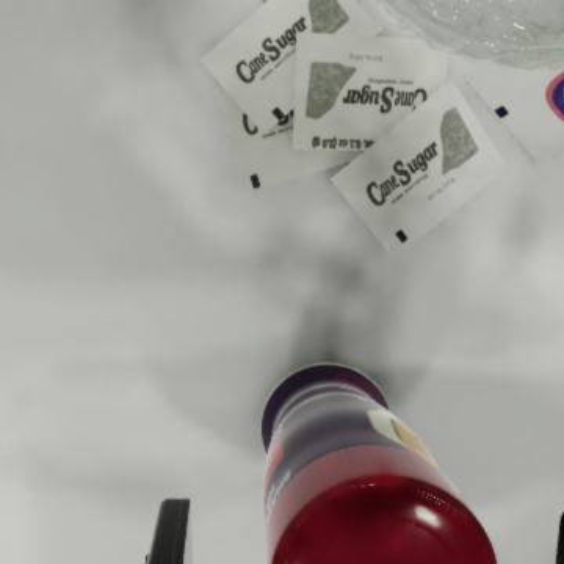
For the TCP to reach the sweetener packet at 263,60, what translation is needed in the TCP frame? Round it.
left: 2 cm; up: 12 cm; forward: 11 cm
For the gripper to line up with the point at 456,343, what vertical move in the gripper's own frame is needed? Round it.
up: 2 cm
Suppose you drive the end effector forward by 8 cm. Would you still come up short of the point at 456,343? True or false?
true
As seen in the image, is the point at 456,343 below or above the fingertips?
above
